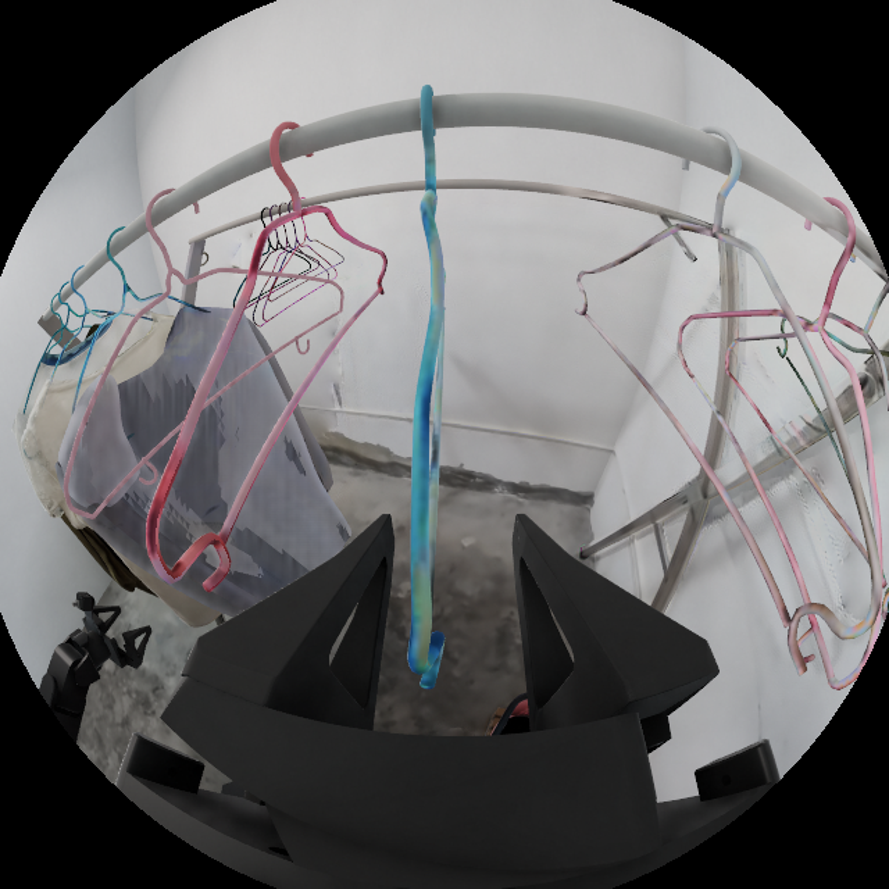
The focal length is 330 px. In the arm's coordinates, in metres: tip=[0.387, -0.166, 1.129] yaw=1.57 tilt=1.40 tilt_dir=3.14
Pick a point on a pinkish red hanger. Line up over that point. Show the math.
Pinkish red hanger: at (232, 328)
Going straight down, the gripper lands at: (454, 718)
Offset right in the picture: about -0.101 m
Offset up in the picture: about 0.061 m
Picture right, in the arm's axes = (cos(yaw), sin(yaw)) = (cos(1.57), sin(1.57)) = (0.001, 1.000)
Picture up, in the arm's axes = (-sin(yaw), cos(yaw)) = (-1.000, 0.001)
Move = offset right * picture right + offset up * picture up = -0.101 * (0.001, 1.000) + 0.061 * (-1.000, 0.001) = (-0.061, -0.101) m
New position = tip + move = (0.387, -0.166) + (-0.061, -0.101) = (0.326, -0.267) m
Distance to move = sqrt((-0.061)^2 + (-0.101)^2) = 0.118 m
Lined up to begin with (within 0.02 m)? 0.118 >= 0.02, so no
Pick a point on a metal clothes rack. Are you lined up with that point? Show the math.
Metal clothes rack: at (522, 117)
Going straight down, the gripper lands at: (454, 718)
Offset right in the picture: about 0.036 m
Offset up in the picture: about 0.111 m
Picture right, in the arm's axes = (cos(yaw), sin(yaw)) = (cos(1.57), sin(1.57)) = (0.001, 1.000)
Picture up, in the arm's axes = (-sin(yaw), cos(yaw)) = (-1.000, 0.001)
Move = offset right * picture right + offset up * picture up = 0.036 * (0.001, 1.000) + 0.111 * (-1.000, 0.001) = (-0.111, 0.036) m
New position = tip + move = (0.387, -0.166) + (-0.111, 0.036) = (0.276, -0.130) m
Distance to move = sqrt((-0.111)^2 + 0.036^2) = 0.117 m
Lined up (within 0.02 m)? 0.117 >= 0.02, so no
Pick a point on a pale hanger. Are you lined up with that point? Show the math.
Pale hanger: at (788, 314)
Going straight down, the gripper lands at: (454, 718)
Offset right in the picture: about 0.140 m
Offset up in the picture: about 0.026 m
Picture right, in the arm's axes = (cos(yaw), sin(yaw)) = (cos(1.57), sin(1.57)) = (0.001, 1.000)
Picture up, in the arm's axes = (-sin(yaw), cos(yaw)) = (-1.000, 0.001)
Move = offset right * picture right + offset up * picture up = 0.140 * (0.001, 1.000) + 0.026 * (-1.000, 0.001) = (-0.026, 0.140) m
New position = tip + move = (0.387, -0.166) + (-0.026, 0.140) = (0.361, -0.026) m
Distance to move = sqrt((-0.026)^2 + 0.140^2) = 0.142 m
Lined up (within 0.02 m)? 0.142 >= 0.02, so no
